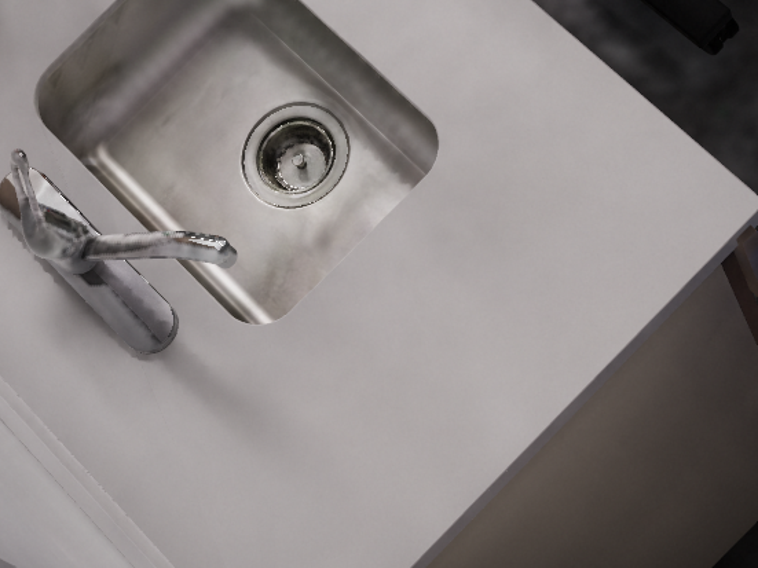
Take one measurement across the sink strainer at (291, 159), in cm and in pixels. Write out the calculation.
True span ≈ 8.0 cm
Edge pixels: (261, 175), (329, 141)
Span in the image = √((329 − 261)² + (175 − 141)²) = 76 px
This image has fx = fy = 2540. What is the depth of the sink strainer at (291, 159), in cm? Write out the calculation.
Distance = focal length × true span ÷ span in the image = 2540 × 8.0 ÷ 76 = 267.4 cm
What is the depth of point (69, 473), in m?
2.297
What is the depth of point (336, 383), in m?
2.360
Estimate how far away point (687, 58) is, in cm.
330.7
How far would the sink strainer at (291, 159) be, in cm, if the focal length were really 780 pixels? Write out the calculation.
Distance = focal length × true span ÷ span in the image = 780 × 8.0 ÷ 76 = 82.1 cm
